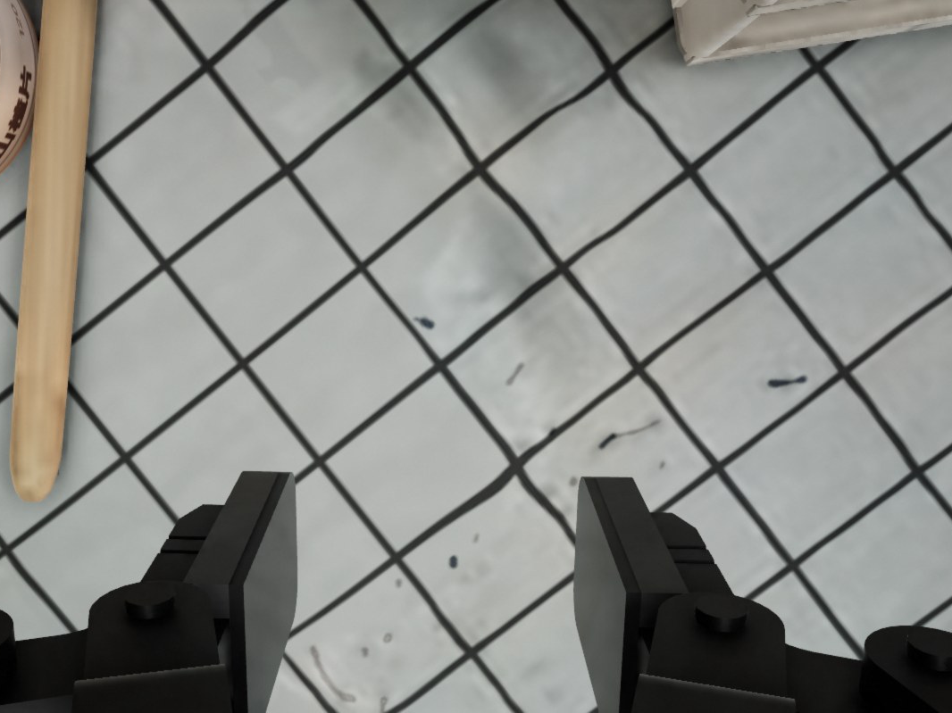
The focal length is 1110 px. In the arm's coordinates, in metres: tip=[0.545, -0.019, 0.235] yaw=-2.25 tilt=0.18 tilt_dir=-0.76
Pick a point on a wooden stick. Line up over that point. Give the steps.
Wooden stick: at (64, 77)
Spot straight below the gripper: (428, 391)
Error right in the picture: about -0.107 m
Error up in the picture: about 0.091 m
Picture right, in the arm's axes = (cos(yaw), sin(yaw)) = (cos(-2.25), sin(-2.25)) = (-0.628, -0.778)
Picture up, in the arm's axes = (-sin(yaw), cos(yaw)) = (0.778, -0.628)
Move = error right * picture right + error up * picture up = -0.107 * (-0.628, -0.778) + 0.091 * (0.778, -0.628) = (0.138, 0.026) m
Target = tip + move = (0.545, -0.019) + (0.138, 0.026) = (0.683, 0.007) m
Distance to move = sqrt(0.138^2 + 0.026^2) = 0.140 m
Already lined up (within 0.02 m)? 0.140 >= 0.02, so no
